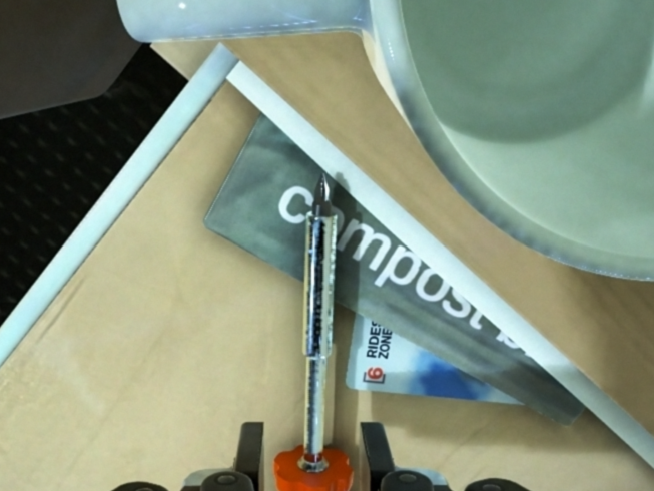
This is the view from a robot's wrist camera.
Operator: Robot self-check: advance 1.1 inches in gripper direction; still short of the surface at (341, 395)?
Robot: yes
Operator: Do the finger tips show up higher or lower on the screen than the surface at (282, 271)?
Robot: lower
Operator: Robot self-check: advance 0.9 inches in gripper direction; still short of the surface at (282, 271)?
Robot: yes
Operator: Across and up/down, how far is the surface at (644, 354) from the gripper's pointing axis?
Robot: right: 4.1 inches, then up: 1.0 inches
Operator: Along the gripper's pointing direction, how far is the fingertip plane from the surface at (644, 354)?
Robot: 0.6 inches
